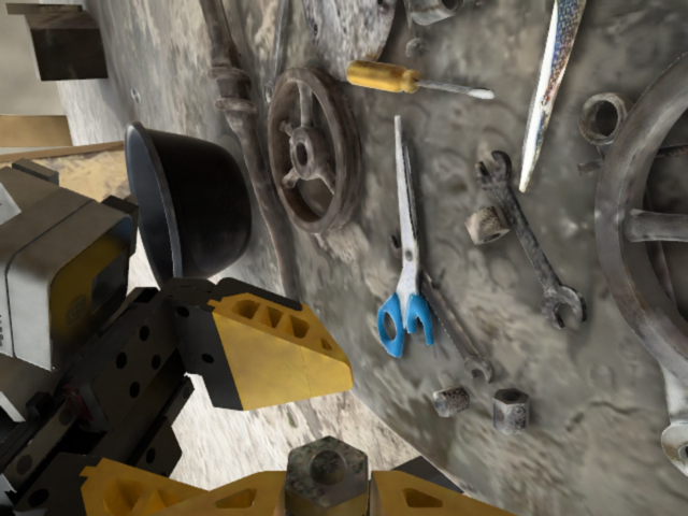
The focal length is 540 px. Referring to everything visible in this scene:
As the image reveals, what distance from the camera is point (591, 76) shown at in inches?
9.81

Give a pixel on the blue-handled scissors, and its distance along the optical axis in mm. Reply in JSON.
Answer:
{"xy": [397, 309], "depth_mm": 422}

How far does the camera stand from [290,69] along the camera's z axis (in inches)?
18.40

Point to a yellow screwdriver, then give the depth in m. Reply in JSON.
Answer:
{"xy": [402, 82], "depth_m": 0.345}

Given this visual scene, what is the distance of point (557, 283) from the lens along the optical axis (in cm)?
28.7

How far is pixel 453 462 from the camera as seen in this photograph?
41.8cm

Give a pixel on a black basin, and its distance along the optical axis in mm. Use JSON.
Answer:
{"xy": [189, 240], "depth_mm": 615}

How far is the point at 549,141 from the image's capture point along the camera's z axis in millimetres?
276

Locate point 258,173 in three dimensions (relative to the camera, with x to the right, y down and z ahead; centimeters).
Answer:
(-9.4, -9.2, 58.9)

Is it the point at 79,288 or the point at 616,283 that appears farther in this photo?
the point at 616,283

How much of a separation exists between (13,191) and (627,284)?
9.31 inches

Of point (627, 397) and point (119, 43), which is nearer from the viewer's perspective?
point (627, 397)

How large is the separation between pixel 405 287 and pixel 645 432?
0.610 ft

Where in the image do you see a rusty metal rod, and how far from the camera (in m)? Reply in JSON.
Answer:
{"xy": [244, 125], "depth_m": 0.581}

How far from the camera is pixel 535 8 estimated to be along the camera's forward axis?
267 millimetres

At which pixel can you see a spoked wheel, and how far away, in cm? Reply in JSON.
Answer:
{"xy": [346, 145], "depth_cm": 43.3}

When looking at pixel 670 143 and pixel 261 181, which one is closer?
pixel 670 143

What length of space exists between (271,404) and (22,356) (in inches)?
4.43

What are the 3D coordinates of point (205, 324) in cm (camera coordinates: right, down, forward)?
(-5.9, 2.8, 22.9)

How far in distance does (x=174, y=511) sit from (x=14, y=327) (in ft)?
0.348

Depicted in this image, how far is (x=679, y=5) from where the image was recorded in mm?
212

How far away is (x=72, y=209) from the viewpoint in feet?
0.534
